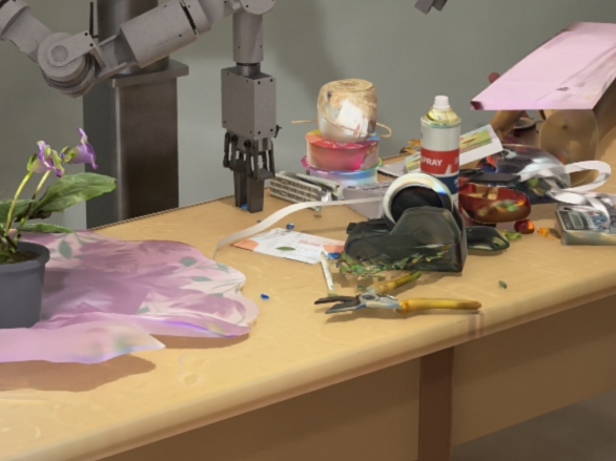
Q1. Which is further into the scene, the point at (x=134, y=14) or the potted plant at (x=9, y=297)?
a) the point at (x=134, y=14)
b) the potted plant at (x=9, y=297)
A1. a)

Q2. Looking at this photo, would you say the large flat pink board at (x=559, y=82) is nearer to the camera than the yellow handled pruning shears at (x=375, y=291)?
a) Yes
b) No
A2. b)

Q3. How far away does the beige twine spool at (x=350, y=113) sit from the point where this was shot?
a) 3.44 meters
b) 6.40 meters
c) 1.85 meters
d) 1.00 meters
A3. a)

Q4. which one is more distant the point at (x=90, y=306) or the point at (x=601, y=117)
a) the point at (x=90, y=306)
b) the point at (x=601, y=117)
A4. b)

Q5. How far is the point at (x=172, y=36) from where the picture was taken?
a) 3.22 meters
b) 6.23 meters
A5. a)

Q6. Using depth, how far is the potted plant at (x=9, y=297) from the large flat pink board at (x=559, y=82)?
a) 1.05 meters
b) 2.02 meters
A6. a)

Q7. Estimate the real-world distance between the beige twine spool at (x=350, y=113) and the yellow handled pruning shears at (x=375, y=291).
a) 5.28 meters
b) 1.12 meters
c) 2.43 meters
d) 0.51 meters
A7. d)

Q8. At what distance from the camera does the point at (x=3, y=32) appear?
a) 1.54 meters
b) 3.19 meters
A8. b)

